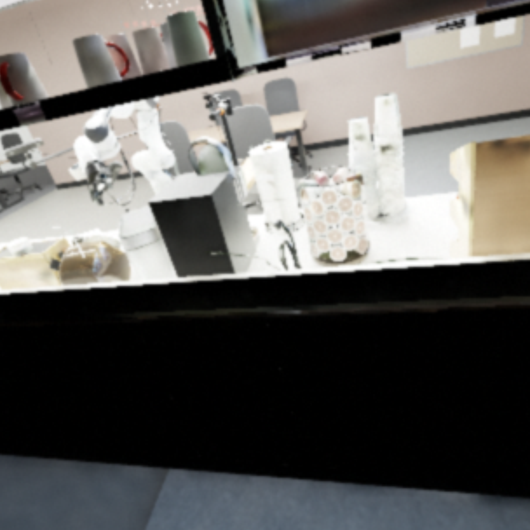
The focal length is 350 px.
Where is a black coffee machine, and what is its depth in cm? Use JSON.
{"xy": [215, 194], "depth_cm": 99.5}
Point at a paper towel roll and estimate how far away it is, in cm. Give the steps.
Pixel: (276, 176)
Endpoints: (258, 186), (292, 179)
Size in pixels = √((292 - 258)² + (186 - 179)²) = 35 px
True size ≈ 12.9 cm
Distance from the camera = focal length × true size / size in pixels = 350 × 12.9 / 35 = 129.0 cm
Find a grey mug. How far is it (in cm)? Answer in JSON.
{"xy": [21, 68], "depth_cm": 86.7}
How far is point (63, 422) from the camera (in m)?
1.507
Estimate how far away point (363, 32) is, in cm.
94.0
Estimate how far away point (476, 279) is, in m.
0.842
